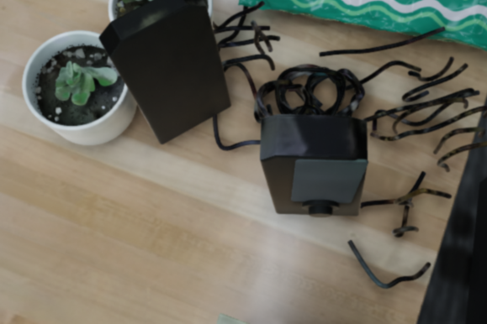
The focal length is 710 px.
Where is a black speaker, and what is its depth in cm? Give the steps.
Location: (170, 94)
Edge pixels: (128, 88), (215, 39)
Span in the image = √((215 - 128)² + (88 - 39)²) = 100 px
Actual span ≈ 6.6 cm
Distance = focal length · actual span / span in the image = 710 · 6.6 / 100 = 46.9 cm
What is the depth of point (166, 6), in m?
0.422
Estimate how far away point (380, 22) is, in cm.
58.3
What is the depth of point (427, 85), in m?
0.553
